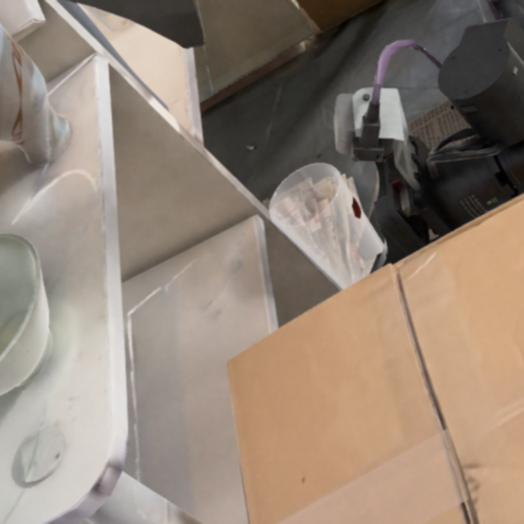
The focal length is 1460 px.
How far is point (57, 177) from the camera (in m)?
0.994
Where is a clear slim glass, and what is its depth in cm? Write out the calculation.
Position in the image: (307, 206)
Edges: (302, 251), (354, 199)
Span in pixels = sqrt((354 - 302)^2 + (251 - 199)^2) = 74 px
Physical span: about 5.6 cm
Distance from the camera = focal length * physical span / span in pixels = 1460 * 5.6 / 74 = 110.5 cm
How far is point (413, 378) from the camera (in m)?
0.784
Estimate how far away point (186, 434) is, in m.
1.093
